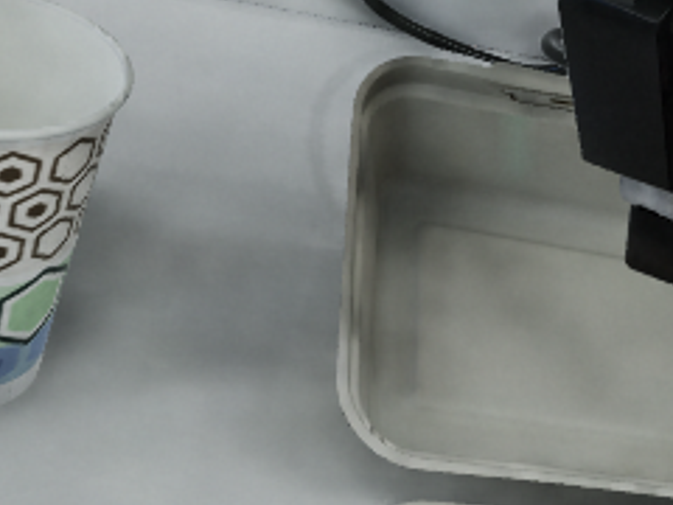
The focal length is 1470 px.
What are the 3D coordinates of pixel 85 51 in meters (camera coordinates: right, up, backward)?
(-0.078, 0.063, -0.472)

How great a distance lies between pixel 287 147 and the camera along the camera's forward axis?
671 millimetres

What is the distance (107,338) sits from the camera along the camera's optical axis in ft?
1.736

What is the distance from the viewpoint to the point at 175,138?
654 millimetres

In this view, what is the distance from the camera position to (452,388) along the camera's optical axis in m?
0.516

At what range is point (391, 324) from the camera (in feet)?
1.728

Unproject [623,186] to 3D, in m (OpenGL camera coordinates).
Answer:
(0.074, 0.017, -0.376)

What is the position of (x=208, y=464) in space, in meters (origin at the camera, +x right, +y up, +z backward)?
(-0.041, -0.069, -0.486)

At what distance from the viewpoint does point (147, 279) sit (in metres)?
0.563

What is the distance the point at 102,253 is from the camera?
57.0cm

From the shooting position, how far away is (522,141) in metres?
0.549

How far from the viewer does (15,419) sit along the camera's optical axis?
0.484 metres

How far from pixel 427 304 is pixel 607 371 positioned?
72mm
